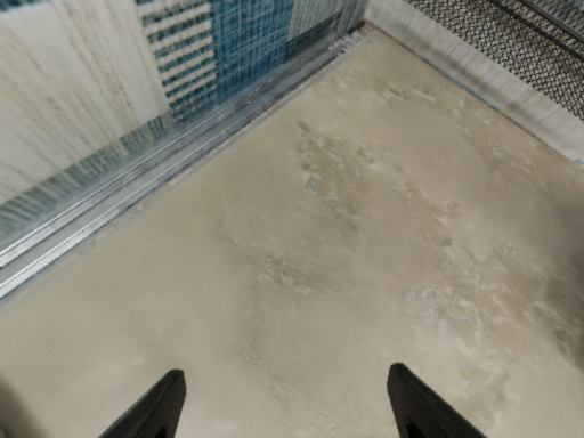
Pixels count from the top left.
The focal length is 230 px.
the black wire mesh rack @ <574, 33> depth estimate: 205 mm.
distance from camera to pixel <72, 145>: 199 mm.
depth to pixel <500, 406>: 194 mm.
pixel <418, 365> vs pixel <429, 78> farther: Pixel <429, 78>.
pixel <292, 50> camera depth: 369 mm.
direct distance the black wire mesh rack @ <574, 33>–pixel <500, 406>: 333 mm.
